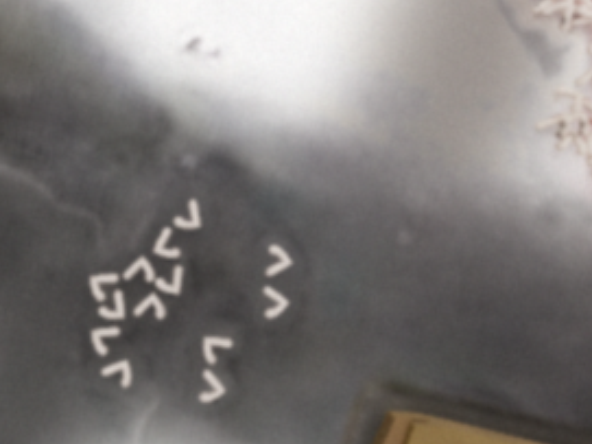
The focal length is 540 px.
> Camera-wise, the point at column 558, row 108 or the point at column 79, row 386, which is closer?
The point at column 79, row 386.
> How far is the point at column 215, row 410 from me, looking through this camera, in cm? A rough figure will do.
Around 14 centimeters.
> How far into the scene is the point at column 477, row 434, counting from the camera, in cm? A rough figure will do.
Around 15 centimeters.
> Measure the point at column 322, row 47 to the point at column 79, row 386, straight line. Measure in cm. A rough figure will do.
Around 11 centimeters.
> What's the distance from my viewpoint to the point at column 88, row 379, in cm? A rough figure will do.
Around 13 centimeters.
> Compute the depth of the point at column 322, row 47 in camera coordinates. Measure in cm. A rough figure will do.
Around 15 centimeters.
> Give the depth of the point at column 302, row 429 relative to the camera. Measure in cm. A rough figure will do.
Around 15 centimeters.
